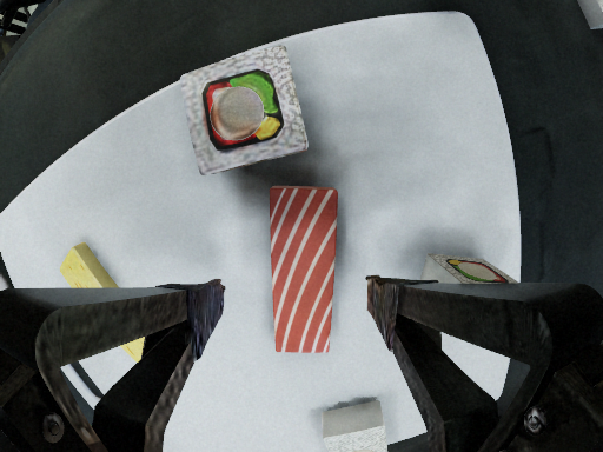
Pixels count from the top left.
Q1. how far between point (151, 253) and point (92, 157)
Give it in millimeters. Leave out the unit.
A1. 60

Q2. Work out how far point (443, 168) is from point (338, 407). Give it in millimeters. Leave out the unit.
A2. 151

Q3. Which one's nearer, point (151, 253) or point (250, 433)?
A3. point (151, 253)

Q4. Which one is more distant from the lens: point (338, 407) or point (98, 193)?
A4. point (338, 407)

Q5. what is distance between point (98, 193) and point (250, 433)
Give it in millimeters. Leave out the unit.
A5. 185

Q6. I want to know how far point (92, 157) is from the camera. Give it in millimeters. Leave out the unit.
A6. 105

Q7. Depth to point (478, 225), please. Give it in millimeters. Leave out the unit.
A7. 112

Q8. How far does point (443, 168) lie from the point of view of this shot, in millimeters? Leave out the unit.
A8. 106

